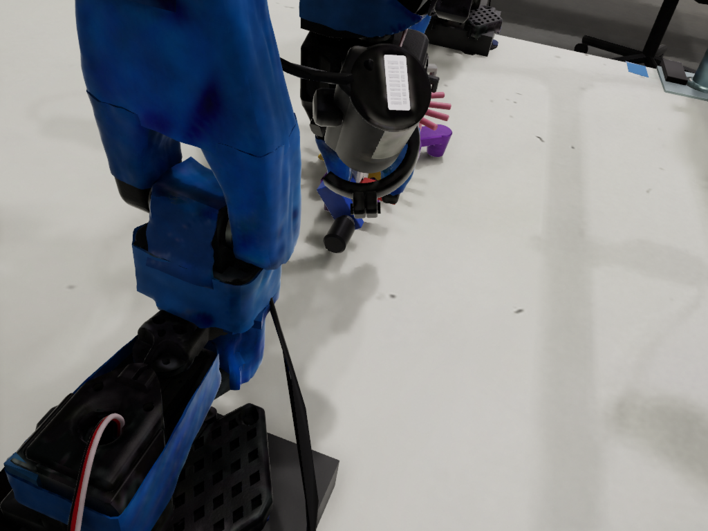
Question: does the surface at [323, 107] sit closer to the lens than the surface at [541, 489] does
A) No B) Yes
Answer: B

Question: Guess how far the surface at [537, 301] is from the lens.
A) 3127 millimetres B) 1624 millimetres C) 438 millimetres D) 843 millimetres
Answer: C

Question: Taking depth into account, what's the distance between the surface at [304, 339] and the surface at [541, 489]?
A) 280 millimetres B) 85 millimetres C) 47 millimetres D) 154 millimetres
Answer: D

